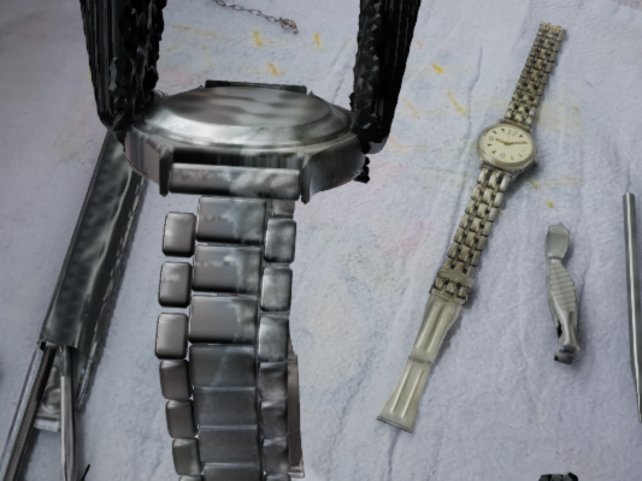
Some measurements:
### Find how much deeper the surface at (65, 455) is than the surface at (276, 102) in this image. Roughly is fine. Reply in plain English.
Along the optical axis, the surface at (65, 455) is offset behind the surface at (276, 102) by 7 inches.

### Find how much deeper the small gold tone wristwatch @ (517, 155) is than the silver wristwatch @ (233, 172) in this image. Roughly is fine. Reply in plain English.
Along the optical axis, the small gold tone wristwatch @ (517, 155) is offset behind the silver wristwatch @ (233, 172) by 12 inches.

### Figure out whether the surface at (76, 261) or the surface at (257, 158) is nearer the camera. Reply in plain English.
Between the surface at (257, 158) and the surface at (76, 261), the lens is nearest to the surface at (257, 158).

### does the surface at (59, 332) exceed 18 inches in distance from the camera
no

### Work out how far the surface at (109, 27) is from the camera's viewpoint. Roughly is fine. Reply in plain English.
The camera sees the surface at (109, 27) at a depth of 5 inches.

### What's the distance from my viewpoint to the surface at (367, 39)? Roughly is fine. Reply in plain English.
The surface at (367, 39) appears at a camera distance of 5 inches.

